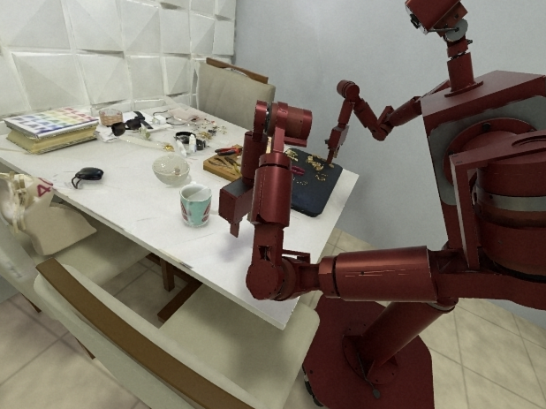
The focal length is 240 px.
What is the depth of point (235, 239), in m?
0.707
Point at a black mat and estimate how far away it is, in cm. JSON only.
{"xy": [318, 193], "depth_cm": 95.2}
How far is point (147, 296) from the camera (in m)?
1.258
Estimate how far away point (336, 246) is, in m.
1.899
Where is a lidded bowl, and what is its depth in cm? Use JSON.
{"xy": [171, 161], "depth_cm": 79.1}
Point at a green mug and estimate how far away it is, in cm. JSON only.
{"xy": [200, 205], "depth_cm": 65.0}
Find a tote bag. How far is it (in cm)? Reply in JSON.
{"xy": [21, 193], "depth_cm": 64.8}
